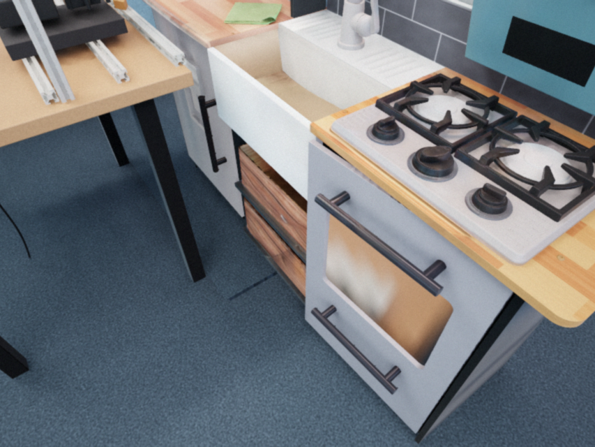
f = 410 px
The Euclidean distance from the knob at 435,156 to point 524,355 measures sixty-nine centimetres.
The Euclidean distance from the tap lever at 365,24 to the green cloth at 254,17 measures twenty-seven centimetres.
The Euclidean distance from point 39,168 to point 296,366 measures one hundred twelve centimetres.
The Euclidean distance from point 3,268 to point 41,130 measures seventy centimetres.
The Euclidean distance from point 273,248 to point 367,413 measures forty-four centimetres.
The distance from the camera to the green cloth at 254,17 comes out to eighty-five centimetres.
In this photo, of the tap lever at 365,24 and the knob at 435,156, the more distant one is the tap lever.
